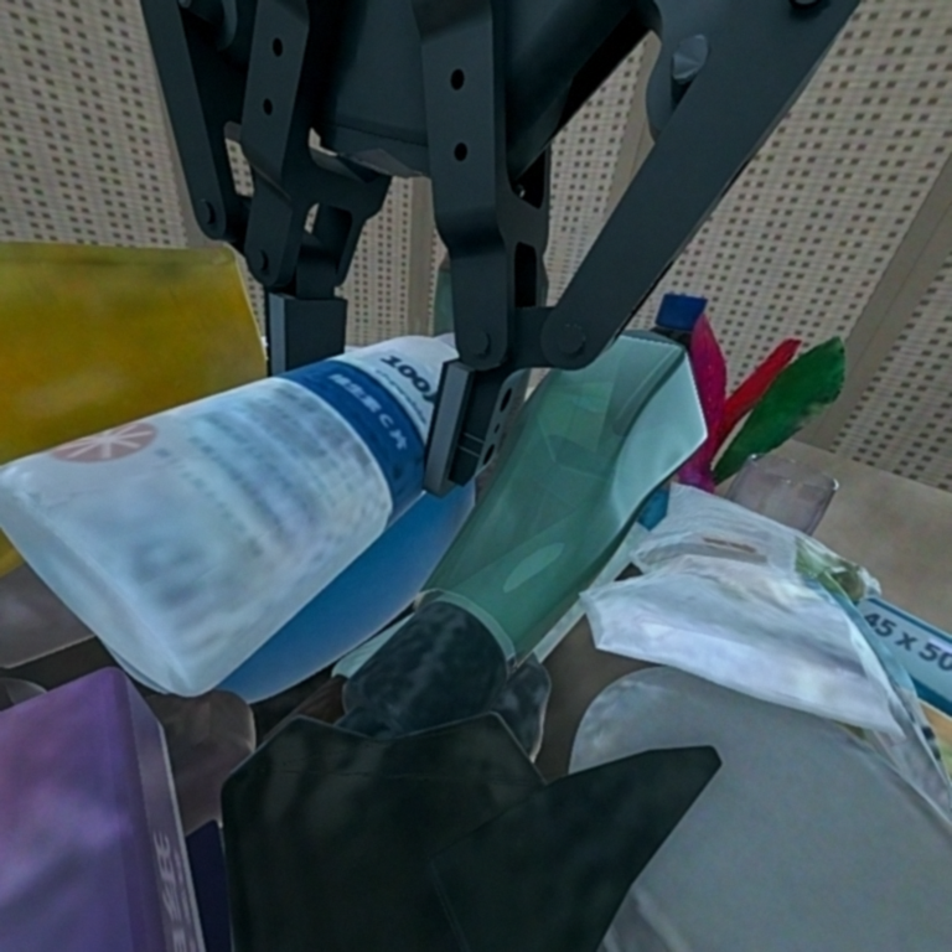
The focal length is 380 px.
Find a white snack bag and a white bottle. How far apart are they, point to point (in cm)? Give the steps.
White snack bag: at (688, 601), depth ≈ 10.3 cm
White bottle: at (264, 461), depth ≈ 6.6 cm
Gap in the image plane ≈ 10.1 cm
Depth gap = 10.3 - 6.6 = 3.7 cm
Distance = sqrt(gap in the image plane^2 + depth gap^2) = sqrt(10.1^2 + 3.7^2) = 10.8 cm
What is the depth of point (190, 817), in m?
0.096
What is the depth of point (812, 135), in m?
0.645
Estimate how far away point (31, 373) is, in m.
0.078
